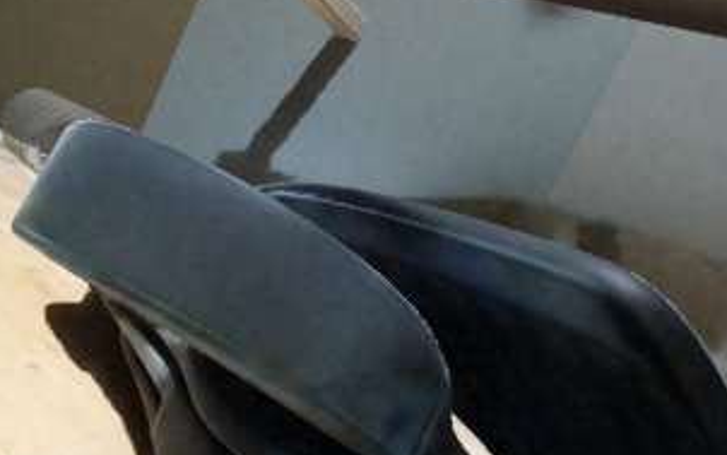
the depth at pixel (152, 369) in inches? Answer: Around 6.2 in.
Figure out whether pixel (470, 253) or pixel (99, 10) is nearer the camera. Answer: Pixel (470, 253) is closer.
Where along the depth axis is pixel (574, 347), counting from the camera in inches? Answer: Looks like 3.3 in.
Which is nearest the camera out of pixel (451, 280) and pixel (73, 143)? Answer: Pixel (73, 143) is nearer.
Distance from camera to pixel (605, 270): does it exceed 2 in? Answer: yes
Estimate how far pixel (73, 143) lies from pixel (99, 10) in the physical scene. Measure in inches. Answer: Somewhere around 31.4 in.
